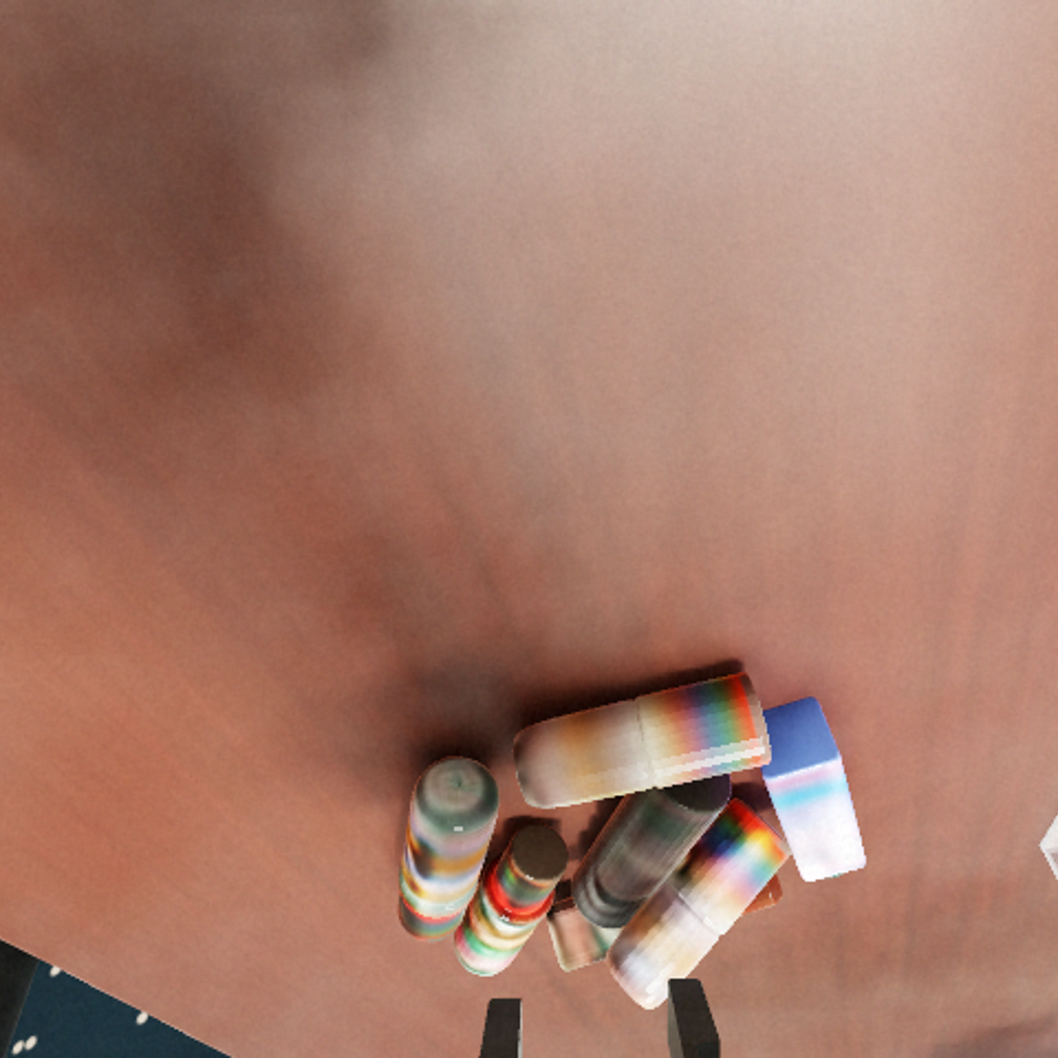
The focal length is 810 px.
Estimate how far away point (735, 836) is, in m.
0.228
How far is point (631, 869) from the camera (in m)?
0.222
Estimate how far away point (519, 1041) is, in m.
0.168
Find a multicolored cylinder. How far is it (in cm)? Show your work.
Location: (543, 854)
Opposite edges: (500, 923), (548, 826)
Apparent size = √((548 - 500)² + (923 - 826)²) = 108 px
Actual size ≈ 3.1 cm
Depth = focal length · actual size / apparent size = 810 · 3.1 / 108 = 23.2 cm
